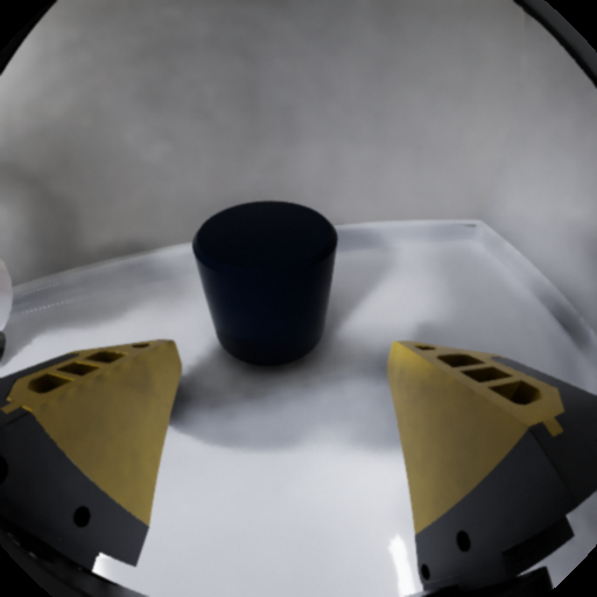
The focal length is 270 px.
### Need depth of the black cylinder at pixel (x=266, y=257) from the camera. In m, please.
The depth is 0.078 m.

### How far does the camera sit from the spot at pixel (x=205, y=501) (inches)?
It's 5.1 in away.

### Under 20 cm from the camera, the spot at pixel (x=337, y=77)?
yes

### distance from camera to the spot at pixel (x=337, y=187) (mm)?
Estimated at 154 mm.

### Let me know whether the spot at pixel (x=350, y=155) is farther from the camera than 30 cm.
no

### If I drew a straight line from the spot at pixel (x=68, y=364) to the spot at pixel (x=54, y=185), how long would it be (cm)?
Straight line: 12.2 cm.

